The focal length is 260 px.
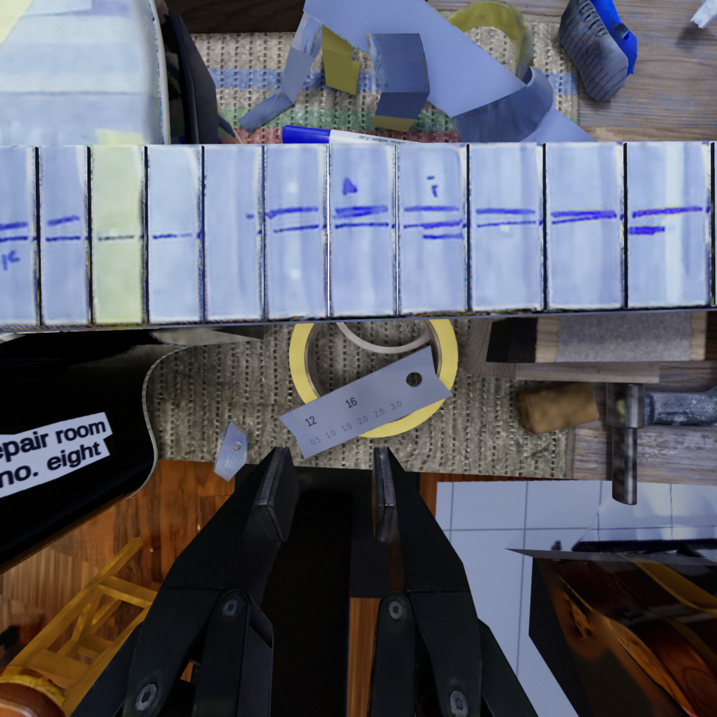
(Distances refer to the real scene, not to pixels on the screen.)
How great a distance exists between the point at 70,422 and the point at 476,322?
22.6 cm

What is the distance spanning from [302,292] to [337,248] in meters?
0.02

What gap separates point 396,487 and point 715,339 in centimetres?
14.2

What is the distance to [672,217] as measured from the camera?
79 millimetres

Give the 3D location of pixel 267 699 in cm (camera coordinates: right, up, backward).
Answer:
(-2.2, -8.4, -6.5)

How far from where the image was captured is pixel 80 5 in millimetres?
82

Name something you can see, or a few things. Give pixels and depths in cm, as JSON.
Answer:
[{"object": "brown sanding block", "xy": [534, 409], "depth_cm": 16.6}, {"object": "yellow masking tape roll", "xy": [303, 376], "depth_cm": 15.6}, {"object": "blue-grey gauge plate", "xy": [318, 422], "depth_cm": 16.0}, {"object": "small blue-grey hexagonal plate", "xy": [230, 457], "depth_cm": 17.9}]

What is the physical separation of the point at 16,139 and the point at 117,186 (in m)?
0.04

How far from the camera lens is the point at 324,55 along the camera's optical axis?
0.15m

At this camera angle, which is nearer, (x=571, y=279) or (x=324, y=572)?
(x=571, y=279)

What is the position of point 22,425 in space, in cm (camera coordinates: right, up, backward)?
(-13.8, -2.8, -10.8)

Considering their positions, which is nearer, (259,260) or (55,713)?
(259,260)

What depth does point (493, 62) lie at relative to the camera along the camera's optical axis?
0.15 m

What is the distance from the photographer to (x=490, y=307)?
78 millimetres

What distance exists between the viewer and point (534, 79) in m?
0.14

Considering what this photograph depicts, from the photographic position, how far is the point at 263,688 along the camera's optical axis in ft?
0.21

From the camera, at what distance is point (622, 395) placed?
168 mm

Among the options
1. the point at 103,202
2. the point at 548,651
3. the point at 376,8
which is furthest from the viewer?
the point at 548,651
